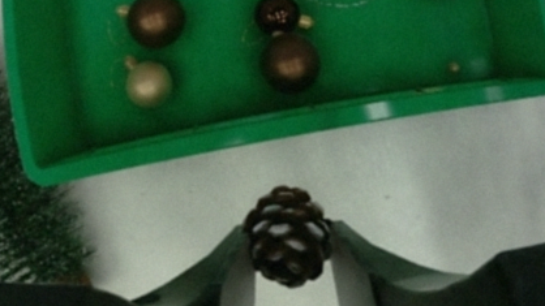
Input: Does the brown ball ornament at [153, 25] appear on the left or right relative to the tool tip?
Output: left
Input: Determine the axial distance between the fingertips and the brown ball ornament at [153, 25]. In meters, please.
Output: 0.122m
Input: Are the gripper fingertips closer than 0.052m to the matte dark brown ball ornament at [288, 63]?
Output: no
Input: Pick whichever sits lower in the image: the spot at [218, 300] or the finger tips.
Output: the spot at [218, 300]
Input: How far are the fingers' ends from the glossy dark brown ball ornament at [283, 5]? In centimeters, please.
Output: 13.8cm
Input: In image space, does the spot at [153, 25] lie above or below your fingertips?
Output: above
